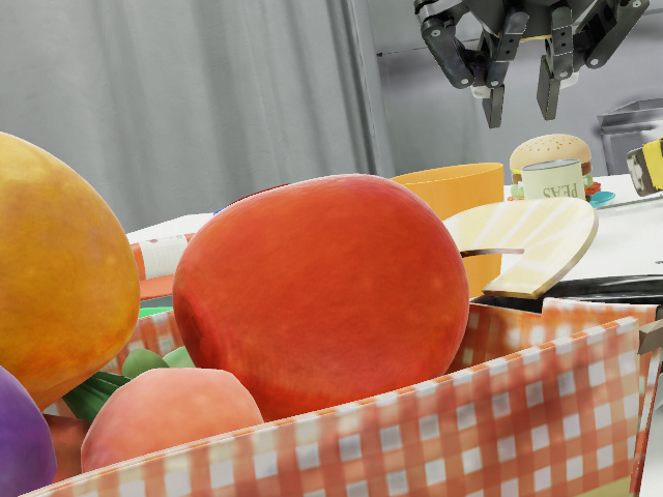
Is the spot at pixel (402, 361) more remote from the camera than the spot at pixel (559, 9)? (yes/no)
No.
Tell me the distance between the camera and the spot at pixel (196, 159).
Depth: 261.1 cm.
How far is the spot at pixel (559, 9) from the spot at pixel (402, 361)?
My estimate is 50.1 cm.
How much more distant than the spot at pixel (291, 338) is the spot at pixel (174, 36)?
215.3 cm.
